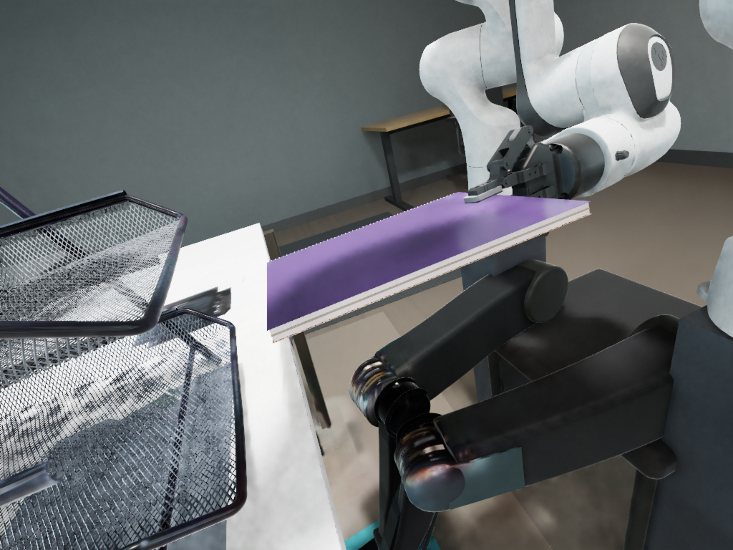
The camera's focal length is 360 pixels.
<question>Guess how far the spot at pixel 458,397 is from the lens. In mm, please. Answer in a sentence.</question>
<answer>The camera sees the spot at pixel 458,397 at a depth of 1251 mm.</answer>
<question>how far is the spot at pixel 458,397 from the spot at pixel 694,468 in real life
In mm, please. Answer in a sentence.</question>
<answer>The 3D distance between the spot at pixel 694,468 and the spot at pixel 458,397 comes to 787 mm.</answer>
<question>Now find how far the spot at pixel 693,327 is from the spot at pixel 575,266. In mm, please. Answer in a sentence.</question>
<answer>As the crow flies, the spot at pixel 575,266 to the spot at pixel 693,327 is 1528 mm.</answer>
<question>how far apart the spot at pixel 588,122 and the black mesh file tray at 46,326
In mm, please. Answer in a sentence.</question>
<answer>The black mesh file tray at 46,326 lies at a distance from the spot at pixel 588,122 of about 532 mm.</answer>
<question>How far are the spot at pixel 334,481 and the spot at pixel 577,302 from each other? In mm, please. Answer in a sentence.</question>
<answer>The 3D distance between the spot at pixel 334,481 and the spot at pixel 577,302 comes to 847 mm.</answer>
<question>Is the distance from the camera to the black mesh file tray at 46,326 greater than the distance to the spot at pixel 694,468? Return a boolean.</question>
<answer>False</answer>
